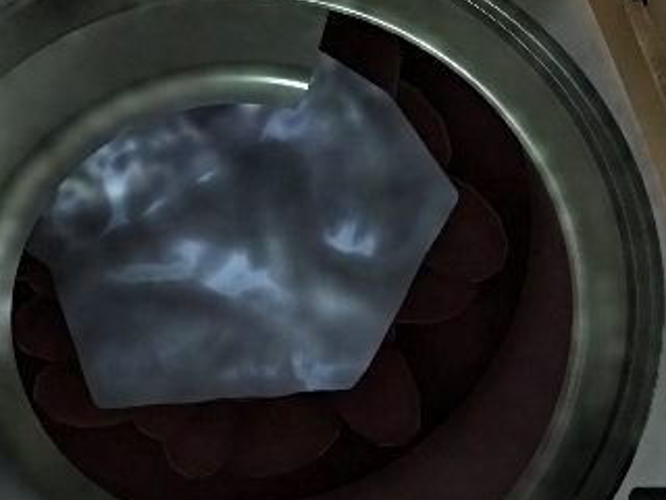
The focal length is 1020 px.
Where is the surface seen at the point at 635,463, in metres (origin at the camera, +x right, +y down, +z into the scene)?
(0.050, 0.036, 0.182)

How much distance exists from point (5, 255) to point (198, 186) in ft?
0.072

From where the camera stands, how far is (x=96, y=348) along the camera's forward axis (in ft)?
0.387

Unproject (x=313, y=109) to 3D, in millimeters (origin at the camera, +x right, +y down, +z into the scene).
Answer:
(-2, -14, 104)

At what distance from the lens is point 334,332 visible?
11.7 centimetres

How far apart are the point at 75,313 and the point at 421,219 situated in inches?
1.61

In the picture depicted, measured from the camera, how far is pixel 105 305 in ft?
0.382

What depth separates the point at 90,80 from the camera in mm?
95

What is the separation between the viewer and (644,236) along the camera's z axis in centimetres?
10.4

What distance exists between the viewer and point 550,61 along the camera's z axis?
98 mm

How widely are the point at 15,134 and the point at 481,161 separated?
6.7cm

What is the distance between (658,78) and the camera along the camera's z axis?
79.7cm

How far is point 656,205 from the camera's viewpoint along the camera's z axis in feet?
0.553

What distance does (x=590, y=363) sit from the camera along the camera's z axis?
0.110m

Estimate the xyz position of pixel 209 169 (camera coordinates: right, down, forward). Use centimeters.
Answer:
(-1.3, -0.9, 10.8)

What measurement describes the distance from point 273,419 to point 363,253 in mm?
40
